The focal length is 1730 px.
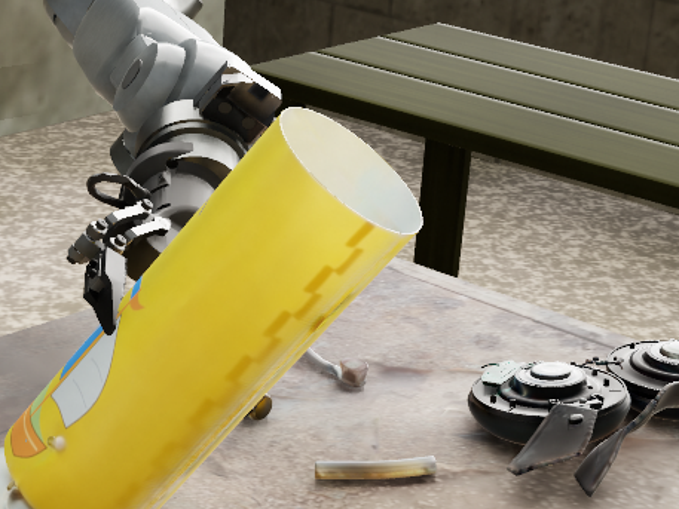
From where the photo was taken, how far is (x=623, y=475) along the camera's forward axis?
46.10 inches

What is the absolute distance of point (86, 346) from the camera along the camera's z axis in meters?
0.91

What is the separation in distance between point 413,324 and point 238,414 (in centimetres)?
52.5

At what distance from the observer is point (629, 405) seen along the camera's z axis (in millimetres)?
1224

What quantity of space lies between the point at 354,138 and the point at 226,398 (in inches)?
5.96

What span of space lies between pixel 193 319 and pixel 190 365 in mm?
24

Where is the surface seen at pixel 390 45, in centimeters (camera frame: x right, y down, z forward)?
(6.8, -28.3, 235.1)

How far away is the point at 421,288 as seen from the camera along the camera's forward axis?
1.48 metres

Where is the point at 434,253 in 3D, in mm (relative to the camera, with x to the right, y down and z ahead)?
(141, -2, 2576)

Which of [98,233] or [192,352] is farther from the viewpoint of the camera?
[98,233]

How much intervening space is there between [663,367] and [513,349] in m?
0.15

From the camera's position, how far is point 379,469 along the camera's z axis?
3.790ft

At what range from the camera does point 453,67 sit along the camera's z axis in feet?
7.42

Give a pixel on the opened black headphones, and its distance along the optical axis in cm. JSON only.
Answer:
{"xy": [538, 392], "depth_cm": 121.2}

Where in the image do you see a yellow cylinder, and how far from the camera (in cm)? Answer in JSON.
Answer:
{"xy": [116, 466], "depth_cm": 89.7}

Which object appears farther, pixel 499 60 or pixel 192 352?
pixel 499 60

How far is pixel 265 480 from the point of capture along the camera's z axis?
1.16m

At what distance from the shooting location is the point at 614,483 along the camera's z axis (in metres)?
1.16
